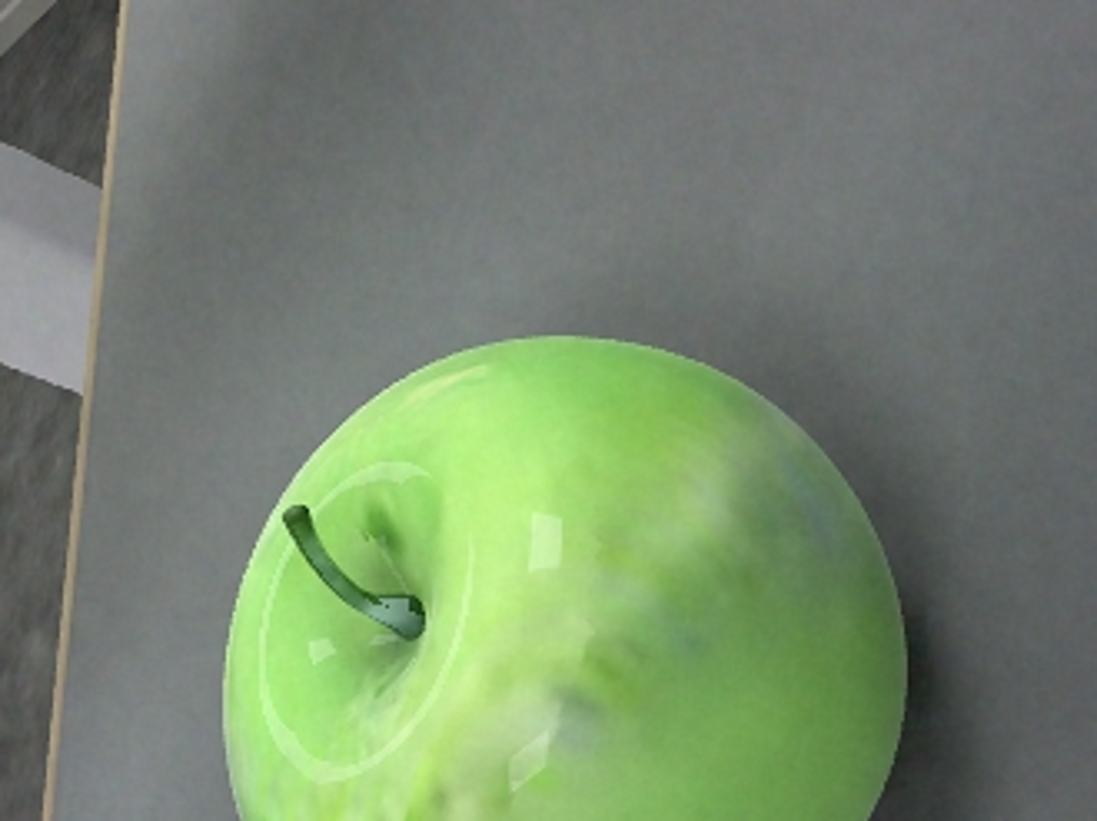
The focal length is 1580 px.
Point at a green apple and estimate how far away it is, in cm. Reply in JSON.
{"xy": [443, 709], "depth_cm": 15.8}
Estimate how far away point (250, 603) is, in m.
0.19
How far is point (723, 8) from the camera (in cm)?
26.5
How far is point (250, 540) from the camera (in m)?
0.32
